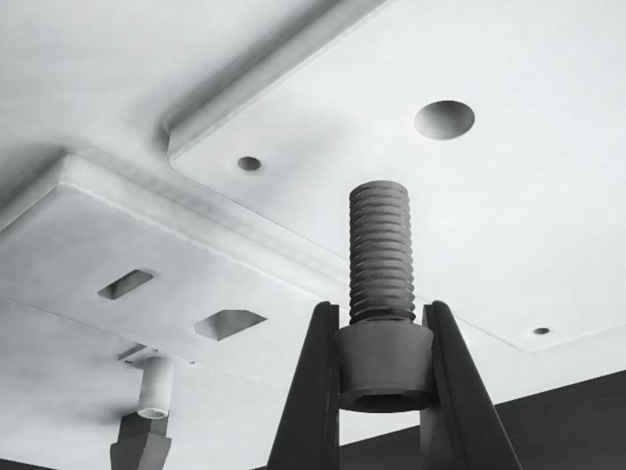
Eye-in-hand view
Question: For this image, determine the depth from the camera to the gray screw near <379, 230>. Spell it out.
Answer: ninety-one millimetres

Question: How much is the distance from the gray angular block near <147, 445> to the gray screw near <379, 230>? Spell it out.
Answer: one hundred seventy-two millimetres

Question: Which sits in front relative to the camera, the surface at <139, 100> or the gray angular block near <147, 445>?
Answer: the surface at <139, 100>

